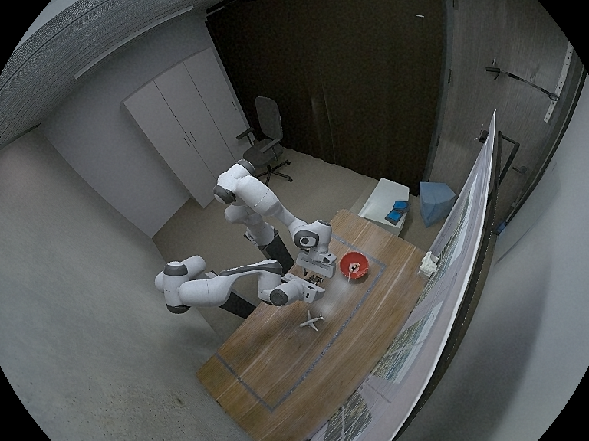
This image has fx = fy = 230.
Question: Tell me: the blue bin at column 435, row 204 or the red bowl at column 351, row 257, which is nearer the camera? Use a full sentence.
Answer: Of the blue bin at column 435, row 204 and the red bowl at column 351, row 257, nearest the camera position is the red bowl.

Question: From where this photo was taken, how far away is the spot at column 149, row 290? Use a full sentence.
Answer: The spot at column 149, row 290 appears at a camera distance of 5.3 feet.

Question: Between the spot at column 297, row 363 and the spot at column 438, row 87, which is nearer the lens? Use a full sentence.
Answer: Comparing the spot at column 438, row 87 with the spot at column 297, row 363, the nearer to the camera is the spot at column 297, row 363.

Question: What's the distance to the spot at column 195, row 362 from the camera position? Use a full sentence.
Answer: The depth at the spot at column 195, row 362 is 4.1 feet.

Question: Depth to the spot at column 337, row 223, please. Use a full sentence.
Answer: Seen from the camera, the spot at column 337, row 223 lies at a depth of 4.8 feet.

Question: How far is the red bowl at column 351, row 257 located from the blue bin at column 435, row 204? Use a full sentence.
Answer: The estimated distance from the blue bin at column 435, row 204 to the red bowl at column 351, row 257 is 4.2 feet.

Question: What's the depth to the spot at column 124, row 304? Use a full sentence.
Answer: The range from the camera to the spot at column 124, row 304 is 3.6 feet.

